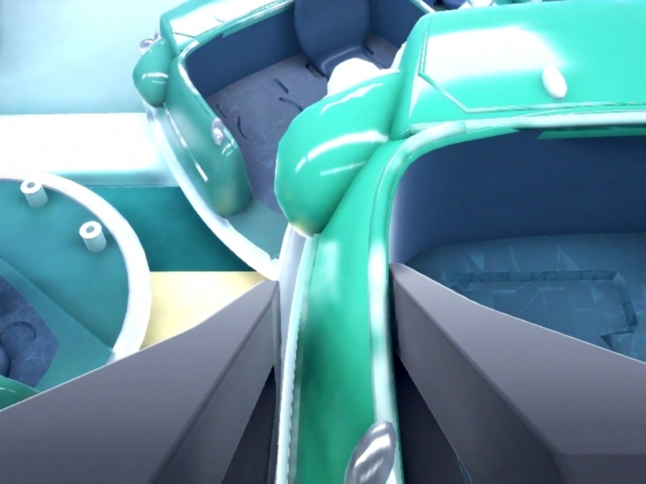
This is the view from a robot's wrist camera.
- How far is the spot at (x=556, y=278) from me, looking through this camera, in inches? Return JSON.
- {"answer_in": 5.3}
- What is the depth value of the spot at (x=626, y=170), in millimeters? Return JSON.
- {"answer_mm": 126}
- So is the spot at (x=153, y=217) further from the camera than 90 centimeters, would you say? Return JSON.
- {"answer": false}
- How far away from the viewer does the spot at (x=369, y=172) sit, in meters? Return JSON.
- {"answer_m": 0.114}
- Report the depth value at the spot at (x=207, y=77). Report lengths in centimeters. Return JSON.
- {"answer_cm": 33.7}
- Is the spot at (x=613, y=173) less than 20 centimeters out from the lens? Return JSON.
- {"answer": true}
